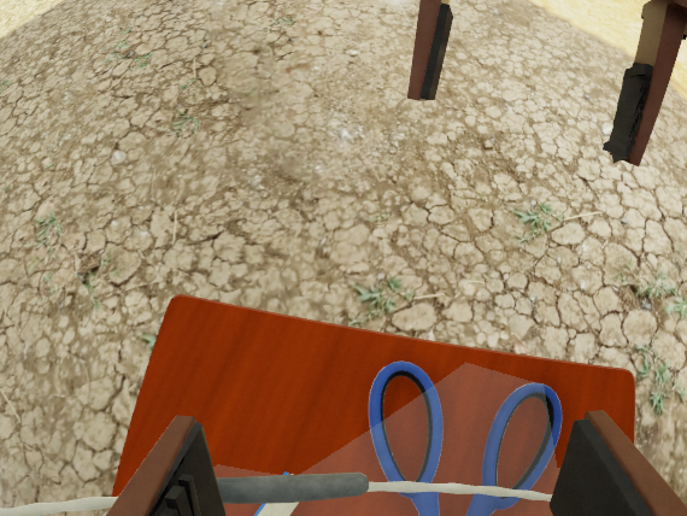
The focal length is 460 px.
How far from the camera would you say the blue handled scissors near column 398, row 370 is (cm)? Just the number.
20.9
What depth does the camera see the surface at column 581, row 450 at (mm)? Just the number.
75
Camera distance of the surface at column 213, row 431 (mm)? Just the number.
206
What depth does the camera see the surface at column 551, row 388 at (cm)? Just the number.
20.1
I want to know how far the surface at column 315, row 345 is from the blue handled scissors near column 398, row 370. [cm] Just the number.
4.4
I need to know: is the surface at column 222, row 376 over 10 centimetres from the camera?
Yes.
